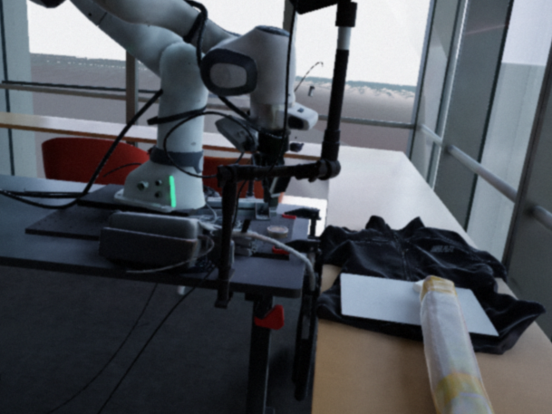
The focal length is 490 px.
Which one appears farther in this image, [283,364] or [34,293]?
[34,293]

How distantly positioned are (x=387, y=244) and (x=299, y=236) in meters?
0.26

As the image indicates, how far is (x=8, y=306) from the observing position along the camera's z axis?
2351 millimetres

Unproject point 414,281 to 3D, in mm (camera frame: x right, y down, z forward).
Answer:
(329, 176, 1165)

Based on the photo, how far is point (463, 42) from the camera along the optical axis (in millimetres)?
2122

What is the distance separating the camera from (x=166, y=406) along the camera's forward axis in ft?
5.83

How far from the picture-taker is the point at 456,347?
0.77 m

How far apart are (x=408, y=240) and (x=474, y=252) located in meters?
0.18

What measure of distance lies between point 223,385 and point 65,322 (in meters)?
0.84

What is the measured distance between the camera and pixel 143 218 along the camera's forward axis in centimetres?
100.0

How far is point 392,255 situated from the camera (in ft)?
4.27

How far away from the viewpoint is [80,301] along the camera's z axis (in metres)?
2.46

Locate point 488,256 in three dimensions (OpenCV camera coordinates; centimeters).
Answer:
(56.9, 13.4, 131.4)

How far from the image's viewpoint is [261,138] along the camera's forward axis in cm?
96.4

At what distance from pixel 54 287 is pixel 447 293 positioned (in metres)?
2.21

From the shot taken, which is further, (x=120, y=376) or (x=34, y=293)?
(x=34, y=293)

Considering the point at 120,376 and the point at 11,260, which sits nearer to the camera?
the point at 11,260
